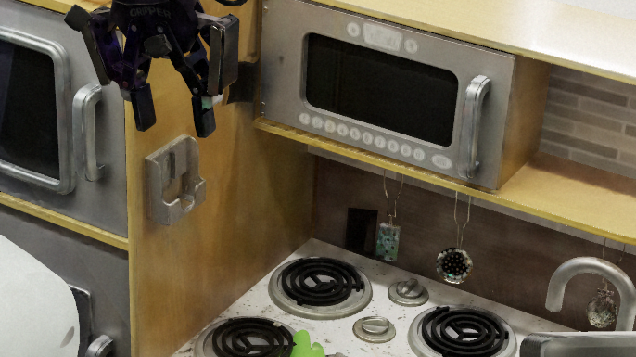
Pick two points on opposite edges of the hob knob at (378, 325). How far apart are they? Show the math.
True size ≈ 3.4 cm
Edge pixels: (361, 325), (389, 325)
Size in pixels = 389 − 361 = 28 px
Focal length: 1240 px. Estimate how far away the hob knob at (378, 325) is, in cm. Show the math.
Distance from the camera = focal length × true size / size in pixels = 1240 × 3.4 / 28 = 150.6 cm
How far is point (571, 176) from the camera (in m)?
1.411
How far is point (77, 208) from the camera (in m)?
1.362
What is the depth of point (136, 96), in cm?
104.1
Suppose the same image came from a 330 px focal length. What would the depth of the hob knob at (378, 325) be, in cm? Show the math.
Distance from the camera = focal length × true size / size in pixels = 330 × 3.4 / 28 = 40.1 cm
